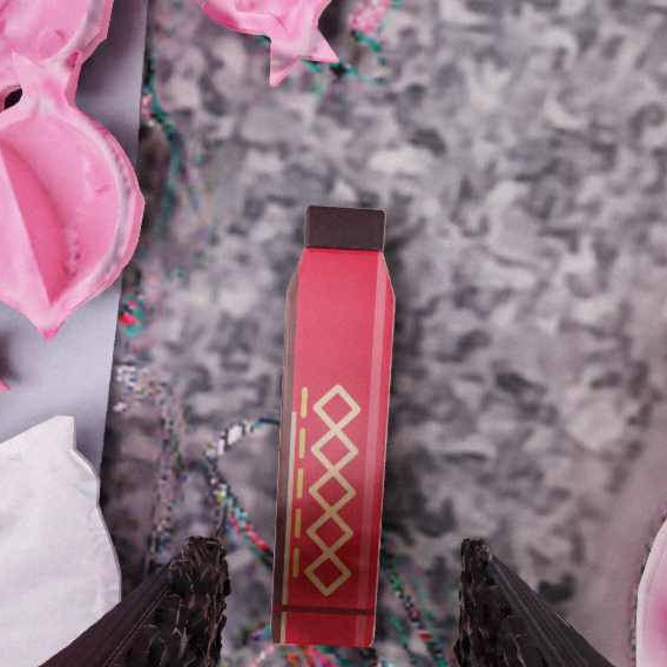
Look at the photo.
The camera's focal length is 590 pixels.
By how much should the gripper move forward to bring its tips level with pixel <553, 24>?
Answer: 1.7in
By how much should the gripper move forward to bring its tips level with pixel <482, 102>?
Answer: 1.6in
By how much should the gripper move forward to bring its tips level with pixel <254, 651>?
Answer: 0.3in
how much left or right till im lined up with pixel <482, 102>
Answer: right 1.0in
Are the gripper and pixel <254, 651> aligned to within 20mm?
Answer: no
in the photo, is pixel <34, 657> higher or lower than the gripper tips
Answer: lower
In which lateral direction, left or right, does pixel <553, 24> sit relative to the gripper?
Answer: right
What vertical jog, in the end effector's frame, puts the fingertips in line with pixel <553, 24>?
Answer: up 3.3in
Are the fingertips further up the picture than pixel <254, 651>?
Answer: yes
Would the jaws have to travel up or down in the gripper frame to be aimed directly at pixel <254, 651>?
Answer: down
